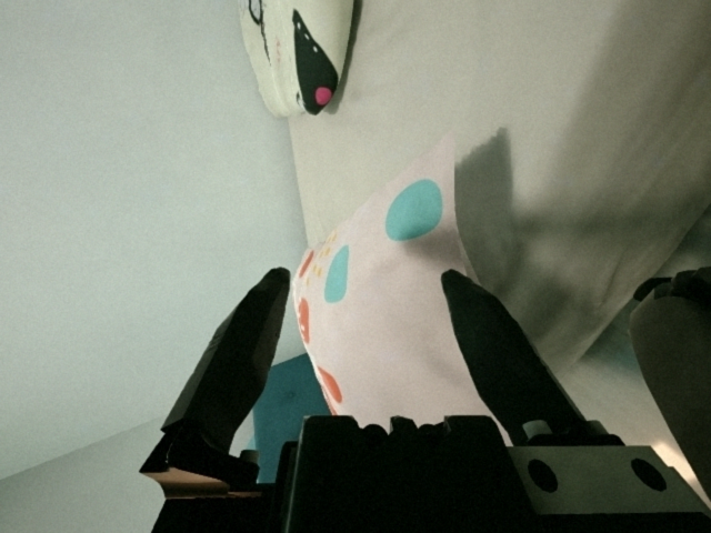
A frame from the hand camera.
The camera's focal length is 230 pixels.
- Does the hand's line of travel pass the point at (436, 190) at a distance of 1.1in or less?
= no
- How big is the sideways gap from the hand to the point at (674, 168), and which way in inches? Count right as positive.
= +9.4
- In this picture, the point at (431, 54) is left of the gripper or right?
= right
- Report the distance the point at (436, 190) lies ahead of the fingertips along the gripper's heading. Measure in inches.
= 2.1
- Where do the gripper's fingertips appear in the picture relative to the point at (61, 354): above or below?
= above
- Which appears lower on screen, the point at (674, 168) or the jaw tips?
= the jaw tips
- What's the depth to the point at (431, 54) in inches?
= 8.3
